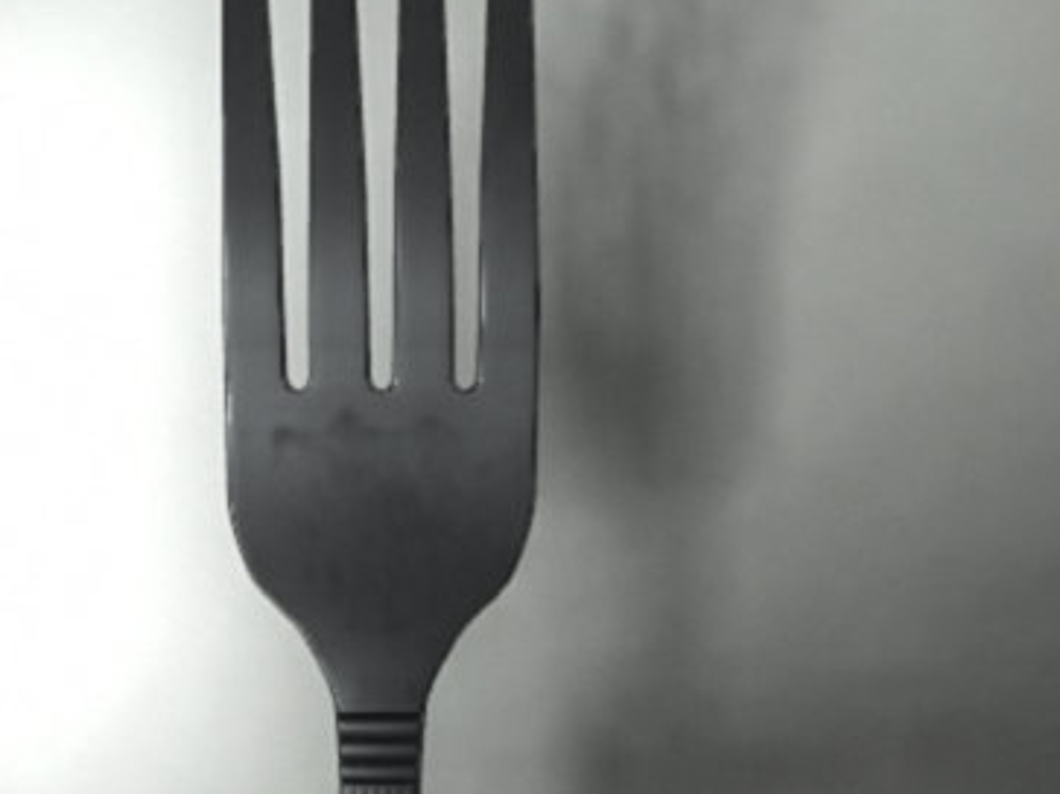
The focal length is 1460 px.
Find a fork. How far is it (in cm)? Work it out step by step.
Position in the image: (360, 550)
Opposite edges: (228, 504), (533, 502)
Apparent size = √((533 - 228)² + (504 - 502)²) = 305 px
Actual size ≈ 2.5 cm
Distance = focal length × actual size / apparent size = 1460 × 2.5 / 305 = 12.0 cm
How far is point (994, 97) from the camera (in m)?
0.162
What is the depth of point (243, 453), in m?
0.120
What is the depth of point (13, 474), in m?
0.171
